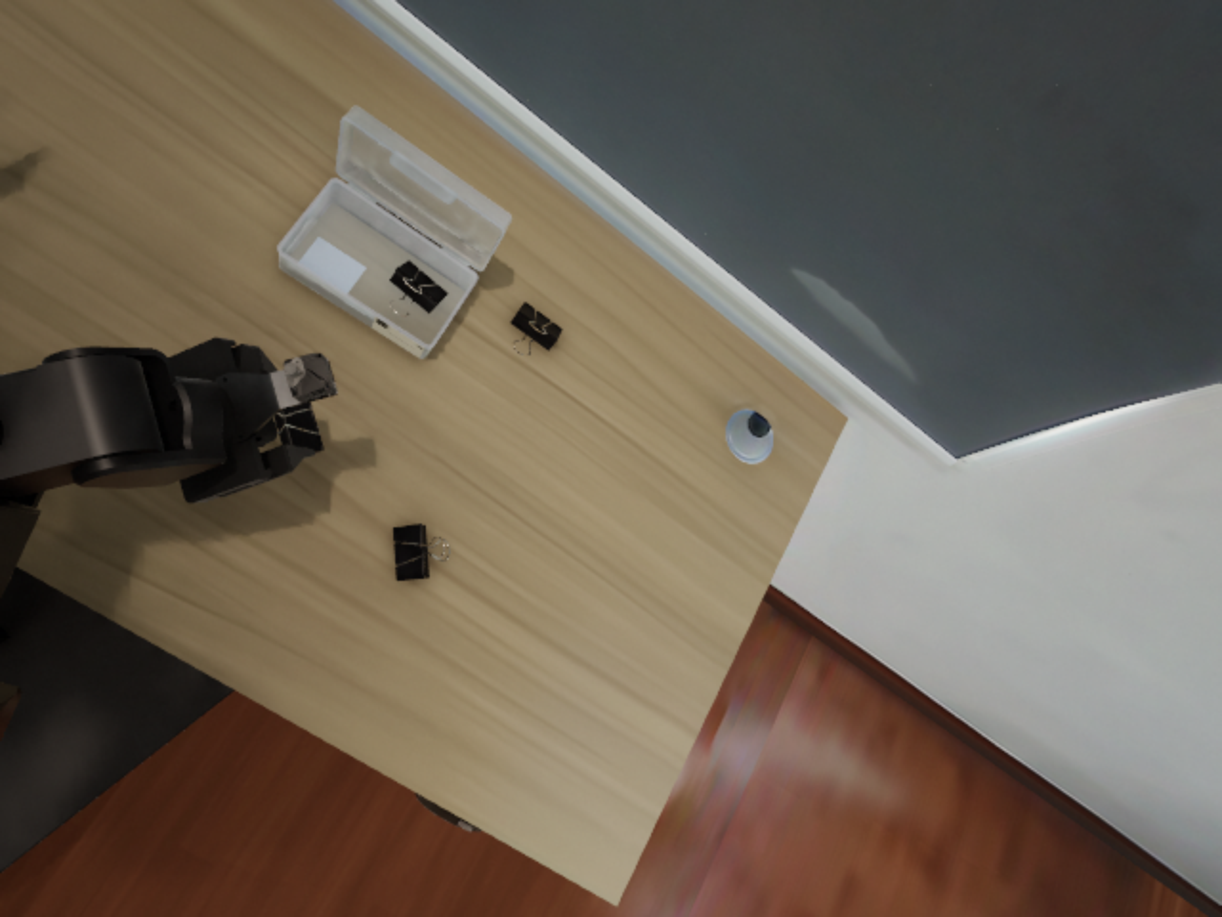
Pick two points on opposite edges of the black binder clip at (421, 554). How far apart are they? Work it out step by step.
Real size ≈ 5.0 cm
Endpoints: (419, 523), (423, 578)
Size in pixels = √((423 − 419)² + (578 − 523)²) = 55 px
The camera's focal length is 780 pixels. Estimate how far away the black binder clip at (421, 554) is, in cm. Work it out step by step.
Distance from the camera = focal length × real size ÷ size in pixels = 780 × 5.0 ÷ 55 = 70.9 cm
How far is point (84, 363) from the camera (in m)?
0.439
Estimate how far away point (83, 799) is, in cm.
100.4
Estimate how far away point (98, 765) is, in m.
1.017
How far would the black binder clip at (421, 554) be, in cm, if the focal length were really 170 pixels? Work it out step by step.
Distance from the camera = focal length × real size ÷ size in pixels = 170 × 5.0 ÷ 55 = 15.5 cm
